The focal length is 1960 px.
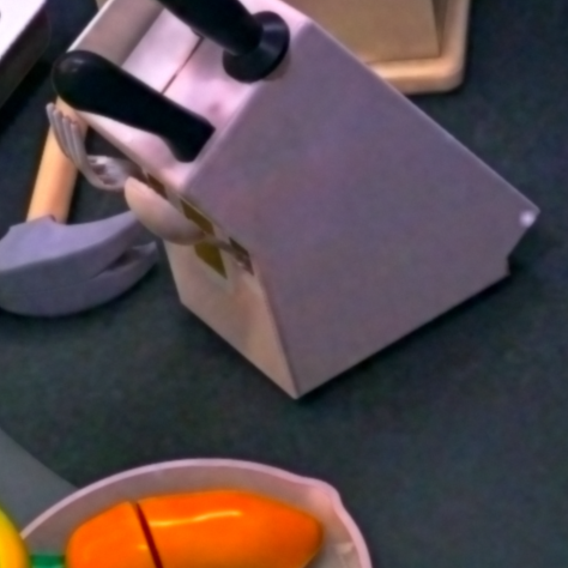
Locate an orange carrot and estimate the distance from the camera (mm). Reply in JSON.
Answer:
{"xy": [120, 555], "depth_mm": 556}

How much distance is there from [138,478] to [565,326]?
0.159 meters

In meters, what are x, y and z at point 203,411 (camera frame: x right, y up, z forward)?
(-0.027, -0.043, 0.657)

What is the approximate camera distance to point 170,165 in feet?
1.916

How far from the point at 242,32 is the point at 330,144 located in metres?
0.053

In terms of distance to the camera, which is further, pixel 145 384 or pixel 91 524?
pixel 145 384

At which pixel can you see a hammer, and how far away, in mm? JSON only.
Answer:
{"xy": [83, 281], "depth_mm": 698}

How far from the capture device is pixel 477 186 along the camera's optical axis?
64.6 centimetres

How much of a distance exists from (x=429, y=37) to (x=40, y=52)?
0.553 feet

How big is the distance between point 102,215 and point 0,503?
185mm

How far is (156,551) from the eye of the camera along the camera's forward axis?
1.841 ft

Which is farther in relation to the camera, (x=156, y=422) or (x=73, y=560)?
(x=156, y=422)

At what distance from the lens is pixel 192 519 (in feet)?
1.842

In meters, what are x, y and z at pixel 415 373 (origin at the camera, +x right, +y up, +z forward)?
(0.044, -0.030, 0.653)

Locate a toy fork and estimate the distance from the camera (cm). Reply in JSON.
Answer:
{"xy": [62, 130], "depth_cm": 62.5}

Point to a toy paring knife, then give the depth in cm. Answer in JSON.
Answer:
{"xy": [109, 85], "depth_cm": 54.9}

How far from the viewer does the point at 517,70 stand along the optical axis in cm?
78.1

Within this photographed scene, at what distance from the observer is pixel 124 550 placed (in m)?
0.556

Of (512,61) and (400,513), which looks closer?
(400,513)

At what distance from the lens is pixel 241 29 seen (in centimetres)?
56.6

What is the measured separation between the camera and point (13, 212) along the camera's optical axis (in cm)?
76.5
